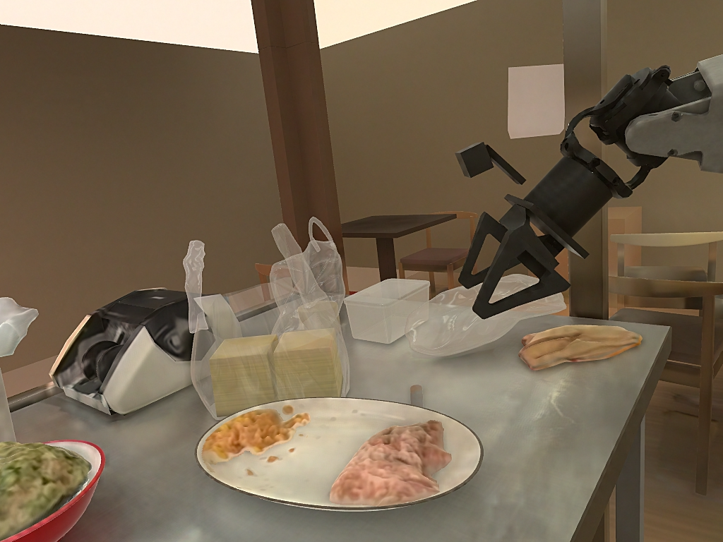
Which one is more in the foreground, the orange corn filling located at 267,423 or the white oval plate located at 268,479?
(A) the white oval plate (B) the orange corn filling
(A) the white oval plate
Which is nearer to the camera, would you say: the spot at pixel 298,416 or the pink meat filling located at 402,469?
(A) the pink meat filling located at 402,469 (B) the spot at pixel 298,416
(A) the pink meat filling located at 402,469
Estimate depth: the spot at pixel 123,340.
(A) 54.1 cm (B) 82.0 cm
(B) 82.0 cm
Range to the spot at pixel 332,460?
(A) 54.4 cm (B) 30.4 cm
(A) 54.4 cm
